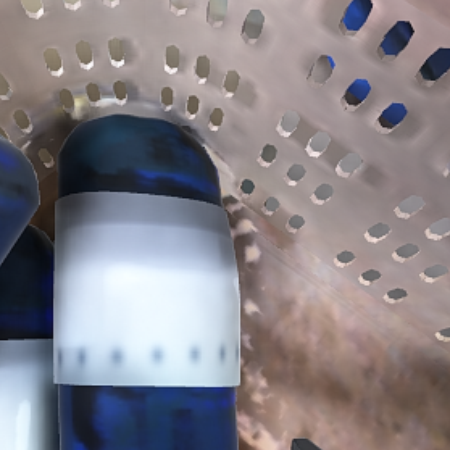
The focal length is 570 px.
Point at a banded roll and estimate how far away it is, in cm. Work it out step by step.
Position in the image: (149, 323)
Edge pixels: (53, 328), (240, 323)
Span in pixels = √((240 − 53)² + (328 − 323)²) = 187 px
Real span ≈ 4.7 cm
Depth = focal length × real span / span in pixels = 570 × 4.7 / 187 = 14.3 cm
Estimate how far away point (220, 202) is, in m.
0.159
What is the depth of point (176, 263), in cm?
13.7
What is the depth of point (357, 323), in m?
0.179
